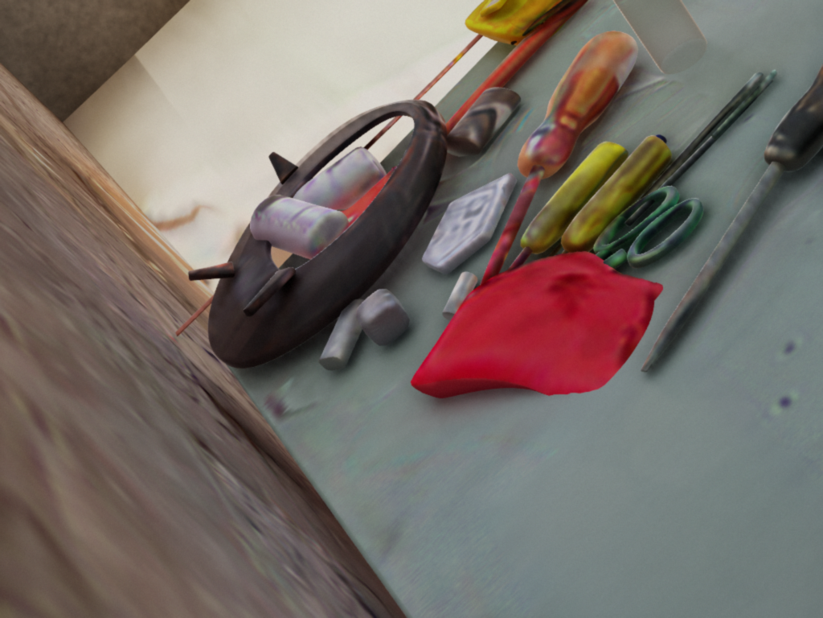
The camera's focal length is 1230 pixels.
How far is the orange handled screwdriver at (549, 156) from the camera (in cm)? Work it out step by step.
Real span ≈ 2.6 cm
Opposite edges: (526, 141), (563, 165)
Apparent span = √((563 - 526)² + (165 - 141)²) = 44 px
Depth = focal length · real span / apparent span = 1230 · 2.6 / 44 = 72.7 cm
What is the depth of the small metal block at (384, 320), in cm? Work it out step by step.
Real span ≈ 3.0 cm
Opposite edges: (366, 298), (398, 337)
Apparent span = √((398 - 366)² + (337 - 298)²) = 50 px
Depth = focal length · real span / apparent span = 1230 · 3.0 / 50 = 73.8 cm
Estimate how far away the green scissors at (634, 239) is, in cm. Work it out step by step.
Real span ≈ 5.5 cm
Opposite edges: (604, 263), (690, 198)
Apparent span = √((690 - 604)² + (263 - 198)²) = 108 px
Depth = focal length · real span / apparent span = 1230 · 5.5 / 108 = 62.6 cm
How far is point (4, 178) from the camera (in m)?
0.907
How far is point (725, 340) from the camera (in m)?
0.560
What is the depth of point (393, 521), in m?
0.625
